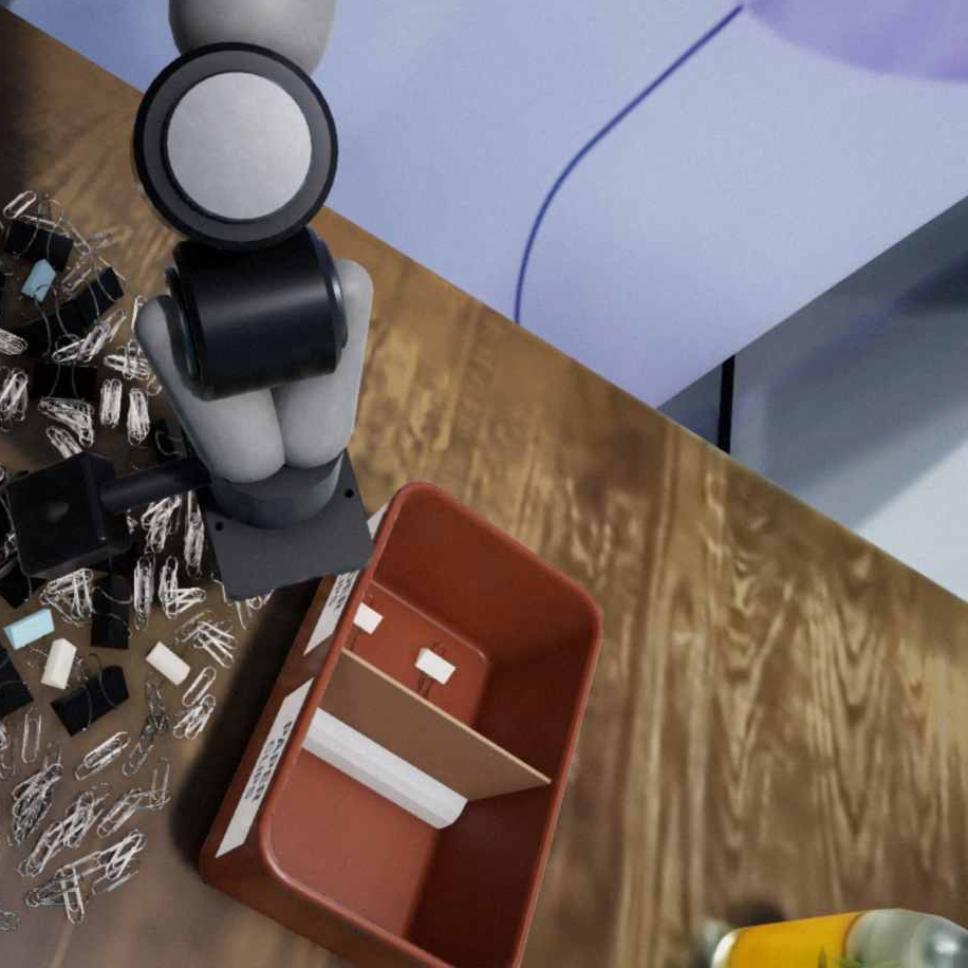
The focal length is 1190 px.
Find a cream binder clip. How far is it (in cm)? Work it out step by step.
Location: (57, 668)
Edge pixels: (53, 641), (63, 688)
Size in the image = sqrt((63 - 53)^2 + (688 - 641)^2) = 48 px
Real size ≈ 2.2 cm
Distance from the camera = focal length * real size / size in the image = 1190 * 2.2 / 48 = 54.5 cm
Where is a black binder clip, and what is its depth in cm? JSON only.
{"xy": [92, 690], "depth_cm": 53.8}
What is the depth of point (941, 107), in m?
0.920
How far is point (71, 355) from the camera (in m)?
0.613
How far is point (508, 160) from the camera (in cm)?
115.3
